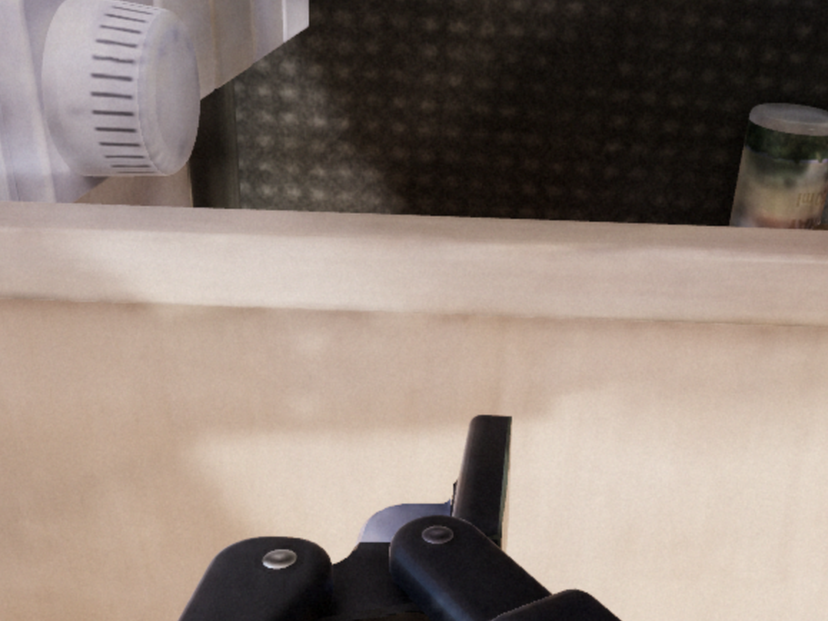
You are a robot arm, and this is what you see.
**Question:** how far sideways is the surface at x=248, y=404 from the tool tip
Tell me briefly.
**Answer:** Best guess: 11.5cm to the left.

**Question:** Determine the axial distance between the fingertips and the surface at x=248, y=404. Tell me briefly.
**Answer:** 7.1cm more.

